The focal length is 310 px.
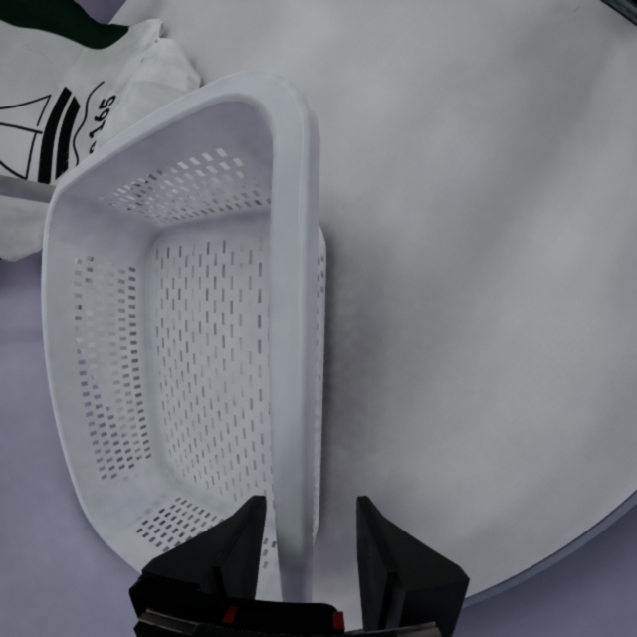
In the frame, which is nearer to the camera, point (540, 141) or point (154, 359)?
point (540, 141)

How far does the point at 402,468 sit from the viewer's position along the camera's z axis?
195 mm

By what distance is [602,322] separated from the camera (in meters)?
0.135

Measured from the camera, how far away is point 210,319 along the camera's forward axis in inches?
9.84

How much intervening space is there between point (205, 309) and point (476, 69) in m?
0.283

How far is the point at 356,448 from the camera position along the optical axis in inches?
8.19

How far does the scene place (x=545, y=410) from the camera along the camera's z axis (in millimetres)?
154

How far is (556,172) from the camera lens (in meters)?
0.139

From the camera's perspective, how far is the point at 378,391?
0.651 ft

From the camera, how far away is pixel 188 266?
0.256 meters

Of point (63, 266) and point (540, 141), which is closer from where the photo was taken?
point (540, 141)

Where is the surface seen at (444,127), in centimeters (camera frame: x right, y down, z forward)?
(8.2, -12.3, 16.5)

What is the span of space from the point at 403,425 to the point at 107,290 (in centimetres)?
28.0

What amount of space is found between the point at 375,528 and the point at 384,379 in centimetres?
10.6

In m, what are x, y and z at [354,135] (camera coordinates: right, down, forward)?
(0.025, -0.126, 0.189)

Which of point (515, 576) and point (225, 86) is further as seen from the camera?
point (515, 576)

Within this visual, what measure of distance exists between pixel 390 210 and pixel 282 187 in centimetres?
11.1
